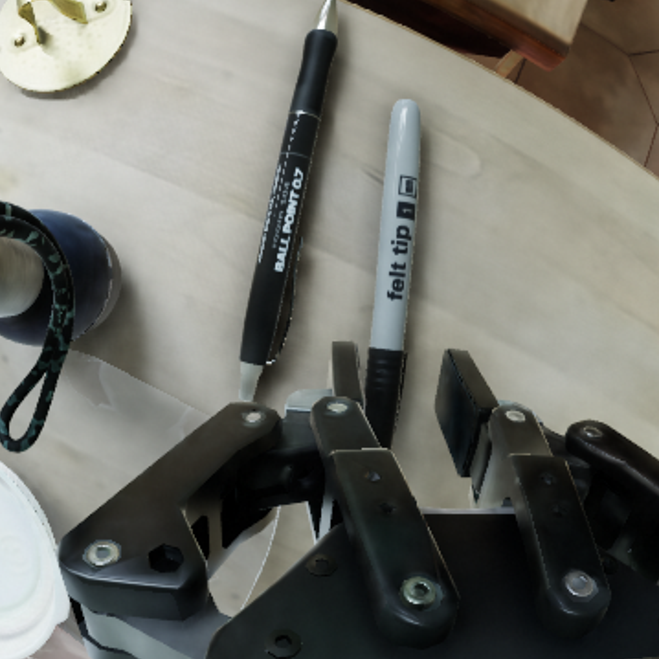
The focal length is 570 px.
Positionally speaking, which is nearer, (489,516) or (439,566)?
(439,566)

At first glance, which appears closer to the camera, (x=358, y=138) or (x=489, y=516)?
(x=489, y=516)

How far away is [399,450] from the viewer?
19.7cm

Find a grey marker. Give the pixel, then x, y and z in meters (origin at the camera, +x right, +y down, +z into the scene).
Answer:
(391, 234), at (0.020, -0.031, 0.182)

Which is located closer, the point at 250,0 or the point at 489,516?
the point at 489,516

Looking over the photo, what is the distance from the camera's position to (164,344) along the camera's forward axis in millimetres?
189

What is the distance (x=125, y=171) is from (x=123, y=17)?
0.061 metres

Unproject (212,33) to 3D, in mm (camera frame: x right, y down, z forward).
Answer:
(-41, -109, 186)

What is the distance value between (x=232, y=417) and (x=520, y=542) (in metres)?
0.062

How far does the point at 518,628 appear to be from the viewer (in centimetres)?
7.3

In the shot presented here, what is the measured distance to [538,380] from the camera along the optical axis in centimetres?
20.0

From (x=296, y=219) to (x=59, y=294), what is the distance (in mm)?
85

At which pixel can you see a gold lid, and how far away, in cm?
(72, 43), 17.8 cm

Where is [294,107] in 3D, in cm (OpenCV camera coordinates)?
(-1.1, -7.4, 18.0)

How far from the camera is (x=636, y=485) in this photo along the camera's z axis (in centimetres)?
10.9

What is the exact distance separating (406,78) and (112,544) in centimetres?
17.9

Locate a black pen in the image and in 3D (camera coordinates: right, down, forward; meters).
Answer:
(279, 213), at (-0.016, -0.037, 0.179)

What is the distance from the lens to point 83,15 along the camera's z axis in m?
0.176

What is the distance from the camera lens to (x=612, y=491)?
120 mm

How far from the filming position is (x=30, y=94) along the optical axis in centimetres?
18.1
